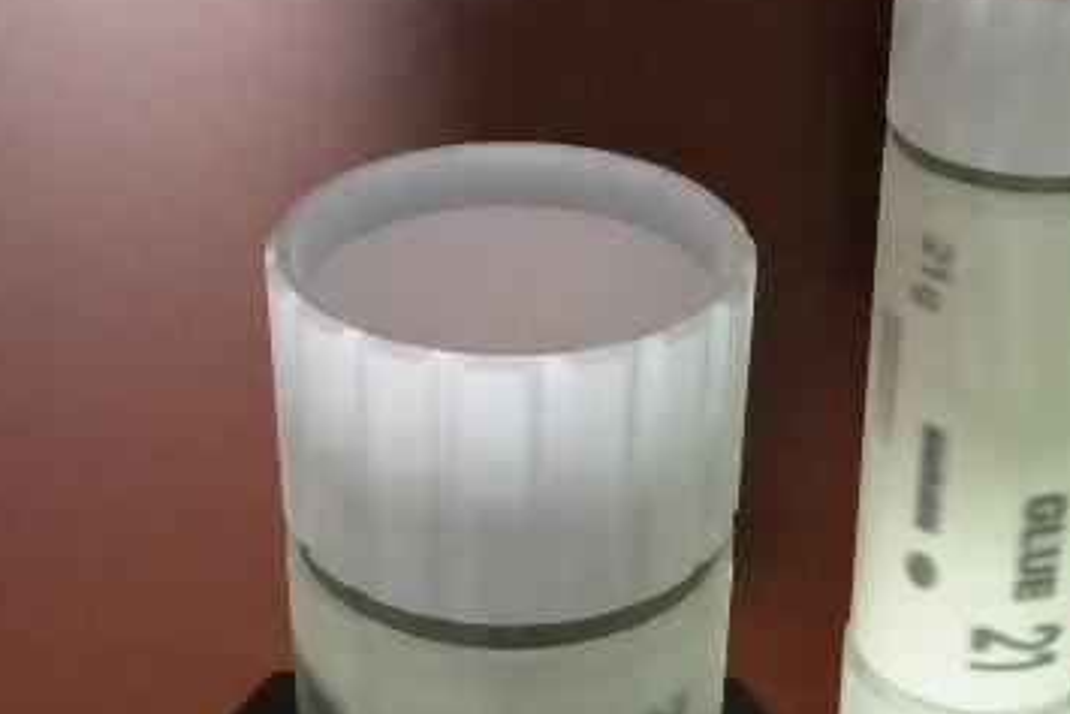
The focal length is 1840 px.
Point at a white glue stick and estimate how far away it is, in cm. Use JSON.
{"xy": [504, 649], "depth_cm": 8.8}
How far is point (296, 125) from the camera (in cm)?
16.9
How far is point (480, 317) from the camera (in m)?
0.09
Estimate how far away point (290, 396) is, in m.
0.09
